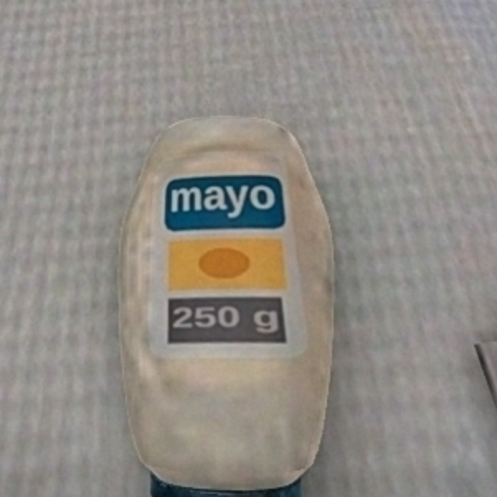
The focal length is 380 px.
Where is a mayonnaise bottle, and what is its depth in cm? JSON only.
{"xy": [194, 416], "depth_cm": 10.3}
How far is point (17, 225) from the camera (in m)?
0.171
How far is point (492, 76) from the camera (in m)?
0.198
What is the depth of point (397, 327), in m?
0.151
